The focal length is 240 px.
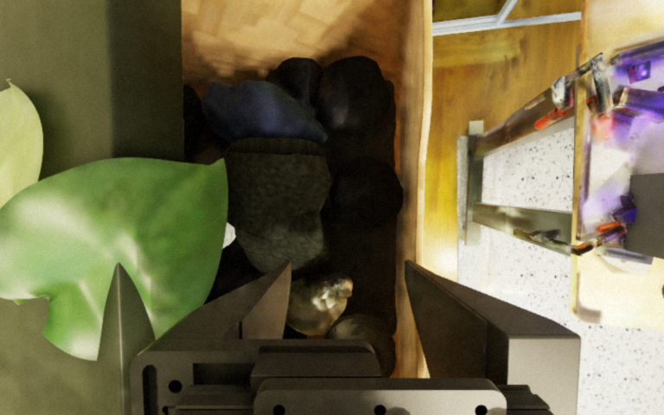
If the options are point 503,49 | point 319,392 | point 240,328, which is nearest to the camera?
point 319,392

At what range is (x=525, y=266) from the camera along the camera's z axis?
53.25 inches

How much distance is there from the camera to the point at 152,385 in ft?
0.204

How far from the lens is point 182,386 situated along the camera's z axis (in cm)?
6.0

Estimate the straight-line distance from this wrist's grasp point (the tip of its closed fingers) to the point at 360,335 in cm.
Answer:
9.6

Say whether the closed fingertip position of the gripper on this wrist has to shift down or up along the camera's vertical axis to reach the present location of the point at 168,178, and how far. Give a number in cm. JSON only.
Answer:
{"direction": "up", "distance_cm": 5.0}

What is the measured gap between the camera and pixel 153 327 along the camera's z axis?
12.2 cm

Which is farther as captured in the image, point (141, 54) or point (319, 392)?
point (141, 54)

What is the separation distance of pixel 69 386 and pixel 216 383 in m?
0.117

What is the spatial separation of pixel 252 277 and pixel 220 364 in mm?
203

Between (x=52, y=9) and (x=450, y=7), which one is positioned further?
(x=450, y=7)

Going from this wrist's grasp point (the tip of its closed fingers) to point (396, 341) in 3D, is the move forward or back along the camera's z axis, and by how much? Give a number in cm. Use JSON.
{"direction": "forward", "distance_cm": 13.6}

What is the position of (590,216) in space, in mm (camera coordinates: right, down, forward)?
(501, 18, 474)

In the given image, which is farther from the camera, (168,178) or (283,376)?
(168,178)

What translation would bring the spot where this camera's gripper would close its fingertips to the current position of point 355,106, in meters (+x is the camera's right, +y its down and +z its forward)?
(0.010, -0.119, 0.054)

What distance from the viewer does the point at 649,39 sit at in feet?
1.478

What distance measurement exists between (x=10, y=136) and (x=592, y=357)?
2.125 meters

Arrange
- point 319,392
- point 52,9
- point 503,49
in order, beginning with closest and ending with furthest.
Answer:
1. point 319,392
2. point 52,9
3. point 503,49

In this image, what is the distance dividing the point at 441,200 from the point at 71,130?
1532 millimetres

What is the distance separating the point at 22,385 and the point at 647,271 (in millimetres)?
835

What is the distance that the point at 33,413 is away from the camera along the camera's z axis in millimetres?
123

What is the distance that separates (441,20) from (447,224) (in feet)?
3.812

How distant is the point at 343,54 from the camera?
228 millimetres

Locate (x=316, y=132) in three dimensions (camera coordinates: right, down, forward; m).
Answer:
(-0.013, -0.063, 0.204)

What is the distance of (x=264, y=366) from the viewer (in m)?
0.056

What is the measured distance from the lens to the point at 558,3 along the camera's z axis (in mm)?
1153

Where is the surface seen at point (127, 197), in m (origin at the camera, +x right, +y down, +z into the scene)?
(-0.085, -0.004, 0.102)
